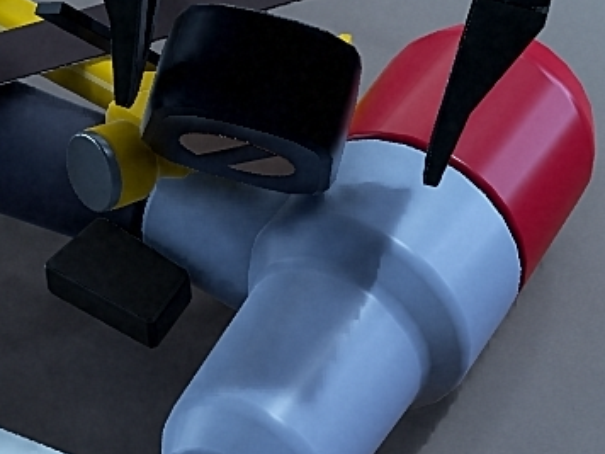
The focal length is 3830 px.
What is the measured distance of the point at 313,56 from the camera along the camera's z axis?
1.115 metres

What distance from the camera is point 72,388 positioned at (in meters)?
1.225

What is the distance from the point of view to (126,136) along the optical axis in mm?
1175

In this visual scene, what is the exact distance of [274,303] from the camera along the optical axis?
1.152 metres

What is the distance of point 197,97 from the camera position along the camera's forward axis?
111.3 centimetres

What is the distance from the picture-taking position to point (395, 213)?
116.3 cm

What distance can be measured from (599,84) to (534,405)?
0.512 feet

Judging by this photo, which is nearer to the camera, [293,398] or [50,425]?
[293,398]

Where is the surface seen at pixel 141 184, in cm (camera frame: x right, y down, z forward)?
(-4.9, -1.3, 117.7)

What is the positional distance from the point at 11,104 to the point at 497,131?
161 millimetres

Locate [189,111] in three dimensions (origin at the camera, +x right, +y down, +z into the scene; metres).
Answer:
(-0.033, -0.034, 1.116)

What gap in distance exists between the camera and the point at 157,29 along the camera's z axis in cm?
124.8

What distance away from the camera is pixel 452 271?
1.163 metres

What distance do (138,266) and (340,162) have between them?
7.2 centimetres

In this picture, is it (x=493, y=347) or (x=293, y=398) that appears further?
(x=493, y=347)

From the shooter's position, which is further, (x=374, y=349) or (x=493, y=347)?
(x=493, y=347)

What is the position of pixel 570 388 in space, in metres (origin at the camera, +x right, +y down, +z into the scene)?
(0.085, 0.051, 1.211)

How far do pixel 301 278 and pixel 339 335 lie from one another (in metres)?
0.025

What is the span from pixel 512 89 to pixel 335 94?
0.344 ft

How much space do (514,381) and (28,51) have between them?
191mm

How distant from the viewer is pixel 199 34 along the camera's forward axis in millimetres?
1120
